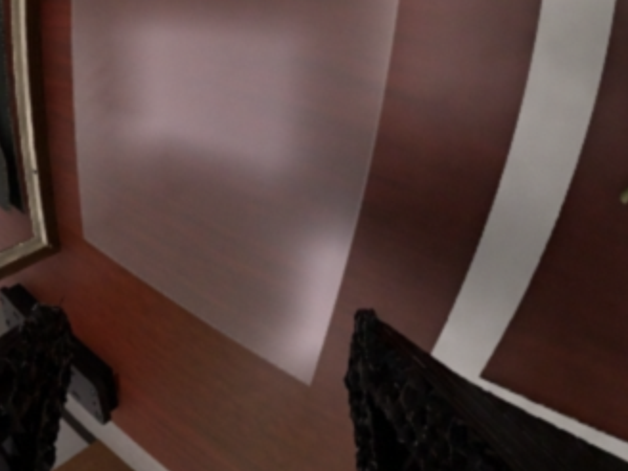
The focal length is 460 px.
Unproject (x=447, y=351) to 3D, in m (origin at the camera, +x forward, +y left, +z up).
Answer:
(0.193, -0.060, -0.051)

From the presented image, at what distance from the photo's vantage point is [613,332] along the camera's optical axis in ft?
0.50

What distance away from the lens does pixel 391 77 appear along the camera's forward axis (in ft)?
0.53

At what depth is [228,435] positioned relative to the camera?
0.32m

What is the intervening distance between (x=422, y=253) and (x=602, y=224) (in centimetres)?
7.3

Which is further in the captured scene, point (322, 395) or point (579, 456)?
point (322, 395)

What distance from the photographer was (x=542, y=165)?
14.4cm

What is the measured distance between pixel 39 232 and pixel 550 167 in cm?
36.0

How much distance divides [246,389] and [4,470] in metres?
0.23

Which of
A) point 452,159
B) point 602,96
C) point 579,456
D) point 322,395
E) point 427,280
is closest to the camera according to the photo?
point 579,456

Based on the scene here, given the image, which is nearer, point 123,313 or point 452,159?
point 452,159

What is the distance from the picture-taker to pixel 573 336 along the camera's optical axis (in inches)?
6.39

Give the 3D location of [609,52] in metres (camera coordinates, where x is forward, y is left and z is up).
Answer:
(0.119, -0.099, 0.054)

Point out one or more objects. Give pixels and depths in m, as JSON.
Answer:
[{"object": "clear panel", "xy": [251, 140], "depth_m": 0.201}]

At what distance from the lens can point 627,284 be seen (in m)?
0.14

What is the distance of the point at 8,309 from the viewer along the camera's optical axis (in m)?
0.43

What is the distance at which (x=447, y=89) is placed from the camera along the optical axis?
6.00 inches
